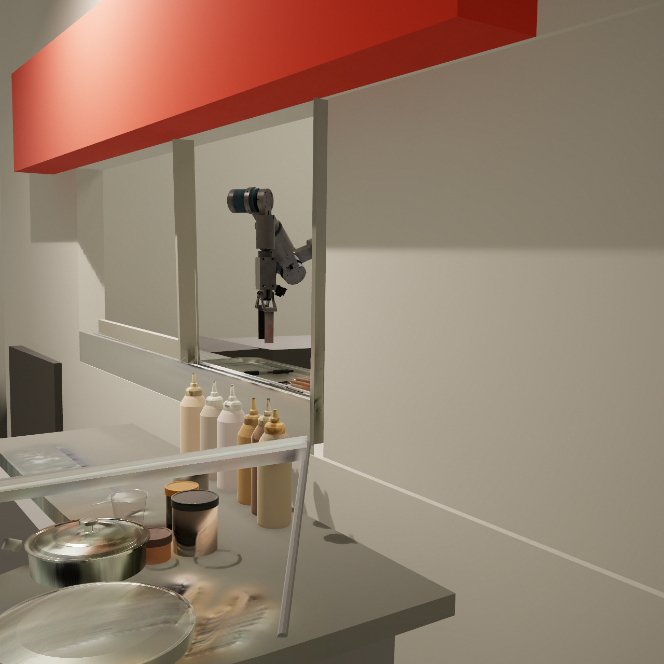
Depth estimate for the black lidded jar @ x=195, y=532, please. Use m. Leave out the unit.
1.1

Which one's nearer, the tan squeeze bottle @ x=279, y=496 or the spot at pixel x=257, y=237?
tan squeeze bottle @ x=279, y=496

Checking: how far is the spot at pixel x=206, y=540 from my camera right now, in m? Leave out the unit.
1.1

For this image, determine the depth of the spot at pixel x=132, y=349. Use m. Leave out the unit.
2.0

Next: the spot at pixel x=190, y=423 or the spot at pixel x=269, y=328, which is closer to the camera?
spot at pixel x=190, y=423

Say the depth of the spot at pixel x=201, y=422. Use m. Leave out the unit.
1.5

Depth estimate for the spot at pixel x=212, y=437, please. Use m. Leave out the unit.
1.5

